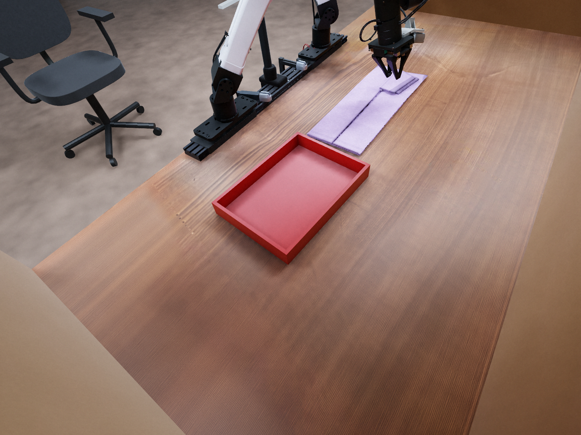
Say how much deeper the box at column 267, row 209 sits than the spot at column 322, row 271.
Approximately 97 mm

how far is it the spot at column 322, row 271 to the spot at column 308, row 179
Approximately 242 mm

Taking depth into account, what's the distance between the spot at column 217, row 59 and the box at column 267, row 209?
Approximately 389 mm

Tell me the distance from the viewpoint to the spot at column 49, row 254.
Approximately 1560 mm

